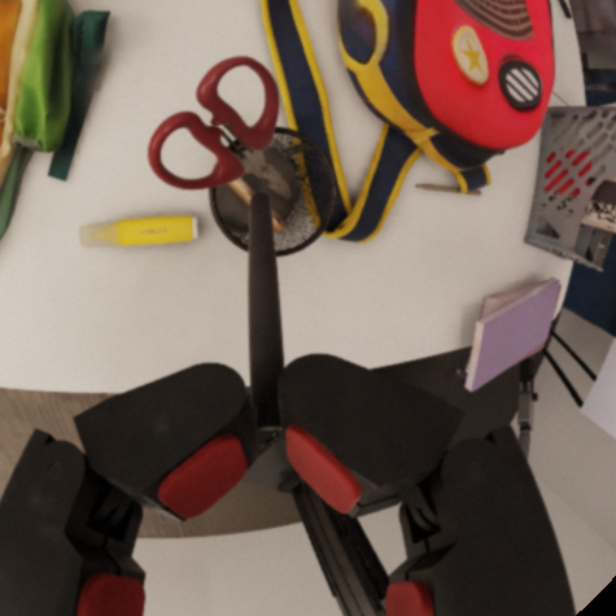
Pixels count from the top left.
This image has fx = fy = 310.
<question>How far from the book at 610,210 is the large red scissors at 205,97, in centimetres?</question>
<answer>~54.4 cm</answer>
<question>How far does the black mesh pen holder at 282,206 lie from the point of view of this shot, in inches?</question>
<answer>~11.5 in</answer>
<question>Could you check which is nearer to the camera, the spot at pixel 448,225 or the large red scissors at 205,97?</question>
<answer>the large red scissors at 205,97</answer>
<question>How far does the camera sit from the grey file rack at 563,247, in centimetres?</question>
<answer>~37.8 cm</answer>
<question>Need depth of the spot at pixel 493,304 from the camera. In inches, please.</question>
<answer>~17.8 in</answer>
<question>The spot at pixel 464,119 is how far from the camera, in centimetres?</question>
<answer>~22.6 cm</answer>
